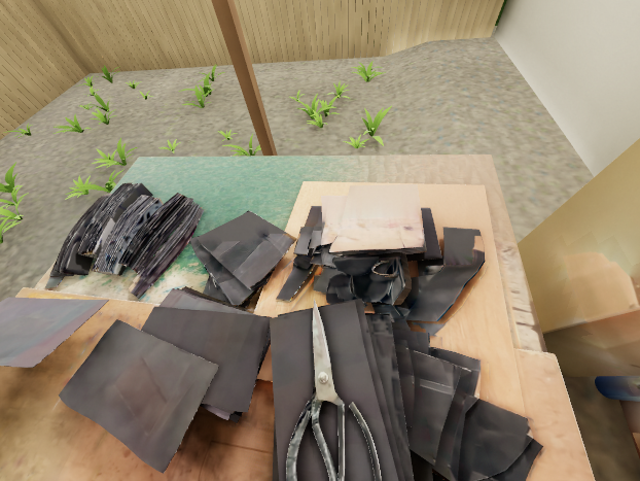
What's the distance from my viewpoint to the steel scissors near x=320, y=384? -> 318 mm
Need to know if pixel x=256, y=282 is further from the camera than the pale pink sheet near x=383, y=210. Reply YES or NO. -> YES
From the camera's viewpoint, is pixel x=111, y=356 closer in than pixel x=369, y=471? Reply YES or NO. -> NO
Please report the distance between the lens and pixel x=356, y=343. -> 346 mm
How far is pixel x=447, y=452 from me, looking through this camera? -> 330 mm
